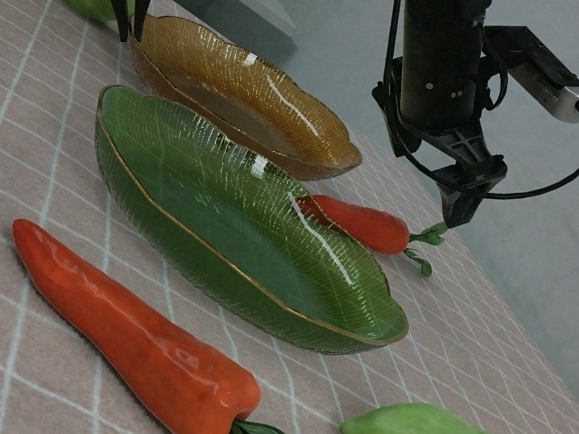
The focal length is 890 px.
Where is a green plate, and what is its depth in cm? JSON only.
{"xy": [240, 229], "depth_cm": 63.8}
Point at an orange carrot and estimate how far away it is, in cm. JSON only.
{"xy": [133, 329], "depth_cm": 37.9}
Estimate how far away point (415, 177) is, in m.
1.349
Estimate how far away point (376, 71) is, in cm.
172.5
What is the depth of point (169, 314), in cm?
46.2
